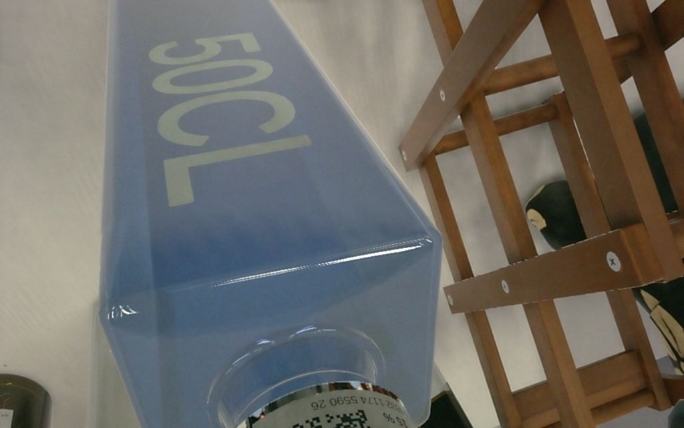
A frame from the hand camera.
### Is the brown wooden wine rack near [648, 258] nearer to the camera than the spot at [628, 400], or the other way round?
The brown wooden wine rack near [648, 258] is in front.

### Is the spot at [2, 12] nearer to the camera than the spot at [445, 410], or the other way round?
The spot at [2, 12] is in front.

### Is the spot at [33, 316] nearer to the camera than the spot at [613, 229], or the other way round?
The spot at [613, 229] is in front.

